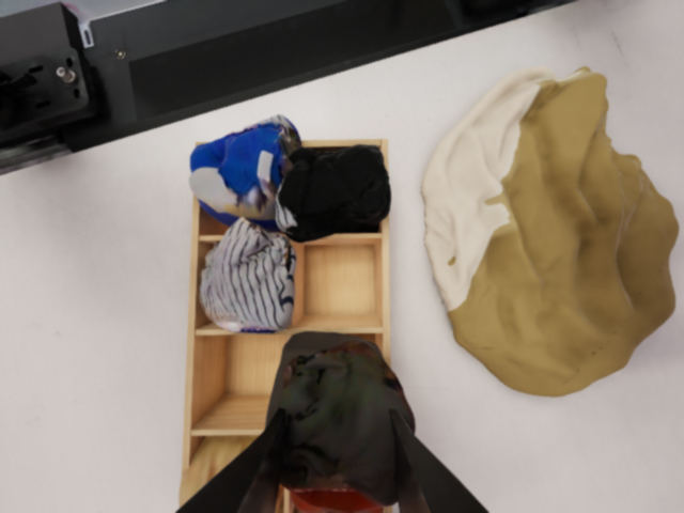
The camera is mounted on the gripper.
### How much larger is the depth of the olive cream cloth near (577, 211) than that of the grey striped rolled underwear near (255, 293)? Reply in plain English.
Roughly 36 mm farther from the camera.

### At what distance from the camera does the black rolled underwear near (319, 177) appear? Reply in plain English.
It's 155 mm away.

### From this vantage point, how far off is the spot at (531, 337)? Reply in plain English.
Maybe 187 mm.

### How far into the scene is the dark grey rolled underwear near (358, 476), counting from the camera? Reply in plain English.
About 105 mm from the camera.

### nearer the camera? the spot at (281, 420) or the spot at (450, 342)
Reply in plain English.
The nearer one is the spot at (281, 420).

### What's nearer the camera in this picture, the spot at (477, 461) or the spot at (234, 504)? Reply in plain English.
The spot at (234, 504) is in front.

